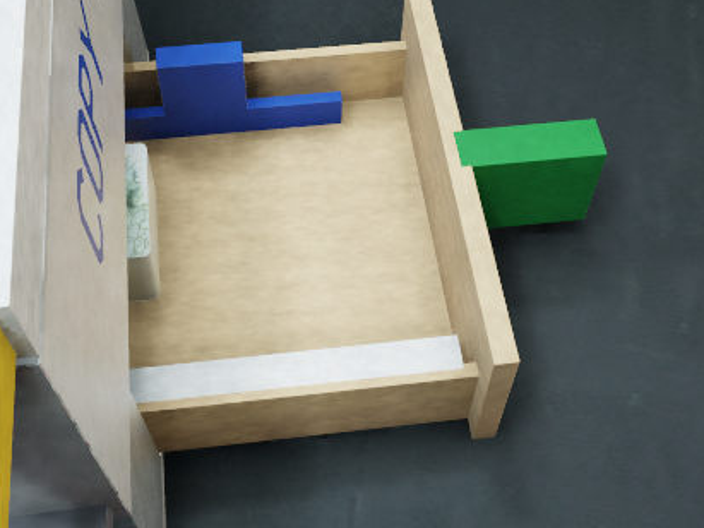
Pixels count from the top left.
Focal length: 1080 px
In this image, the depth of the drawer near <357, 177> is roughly 314 mm.
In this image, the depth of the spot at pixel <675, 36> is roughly 346 mm.
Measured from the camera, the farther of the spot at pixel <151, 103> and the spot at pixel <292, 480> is the spot at pixel <151, 103>.
